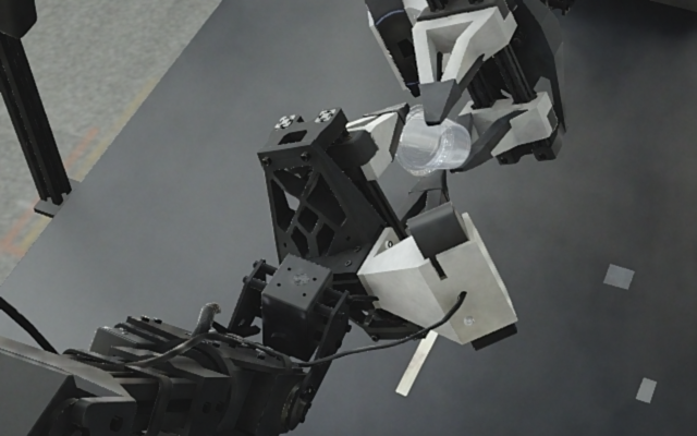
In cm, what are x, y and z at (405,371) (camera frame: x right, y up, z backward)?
(4.1, -11.0, -89.9)

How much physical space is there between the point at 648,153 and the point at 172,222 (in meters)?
0.39

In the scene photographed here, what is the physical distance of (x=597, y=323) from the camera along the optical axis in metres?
0.92

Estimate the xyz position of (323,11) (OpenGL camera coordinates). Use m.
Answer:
(-0.023, 0.190, -1.152)

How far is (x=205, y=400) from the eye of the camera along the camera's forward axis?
1.738ft

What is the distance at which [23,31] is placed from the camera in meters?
0.89

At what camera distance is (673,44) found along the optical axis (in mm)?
1100

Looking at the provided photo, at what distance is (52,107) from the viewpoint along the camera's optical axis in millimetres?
2156

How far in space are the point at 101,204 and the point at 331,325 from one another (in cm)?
40.9

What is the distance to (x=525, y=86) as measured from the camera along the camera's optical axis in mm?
836

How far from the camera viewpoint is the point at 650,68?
3.552 feet

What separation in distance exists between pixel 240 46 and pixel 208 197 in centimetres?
17.9

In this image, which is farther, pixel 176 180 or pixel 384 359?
pixel 176 180

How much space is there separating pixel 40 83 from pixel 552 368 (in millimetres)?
1510

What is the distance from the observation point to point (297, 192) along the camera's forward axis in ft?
2.32

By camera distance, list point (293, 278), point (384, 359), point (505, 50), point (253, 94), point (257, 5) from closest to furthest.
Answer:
point (293, 278)
point (505, 50)
point (384, 359)
point (253, 94)
point (257, 5)

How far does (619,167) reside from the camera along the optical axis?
3.321 feet

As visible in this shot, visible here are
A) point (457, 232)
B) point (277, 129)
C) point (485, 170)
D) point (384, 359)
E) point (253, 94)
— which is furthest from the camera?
point (253, 94)

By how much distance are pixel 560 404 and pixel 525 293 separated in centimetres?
9.8

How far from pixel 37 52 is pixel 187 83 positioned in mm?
1232

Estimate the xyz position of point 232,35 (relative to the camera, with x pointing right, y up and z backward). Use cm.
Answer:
(-10.5, 16.5, -113.8)

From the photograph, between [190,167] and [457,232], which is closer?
[457,232]

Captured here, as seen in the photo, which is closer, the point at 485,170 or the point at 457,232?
the point at 457,232
